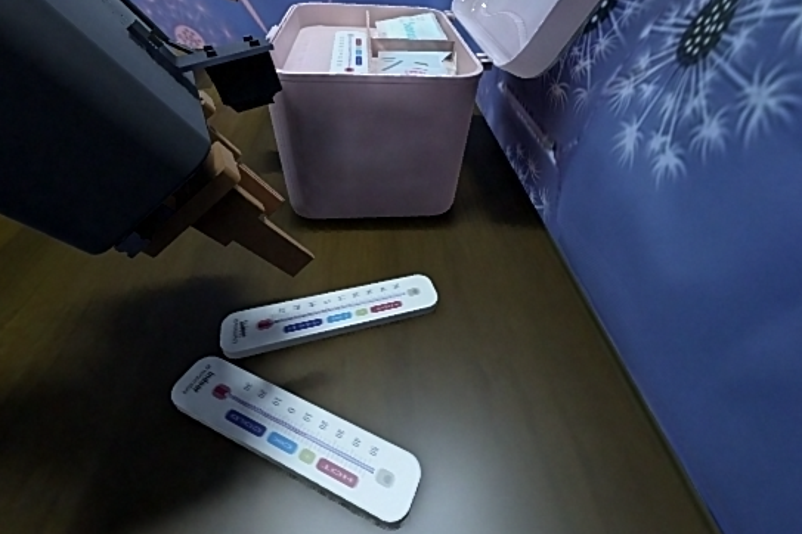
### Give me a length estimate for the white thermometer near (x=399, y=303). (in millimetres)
143 mm

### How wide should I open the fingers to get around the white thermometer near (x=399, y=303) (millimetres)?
30 mm

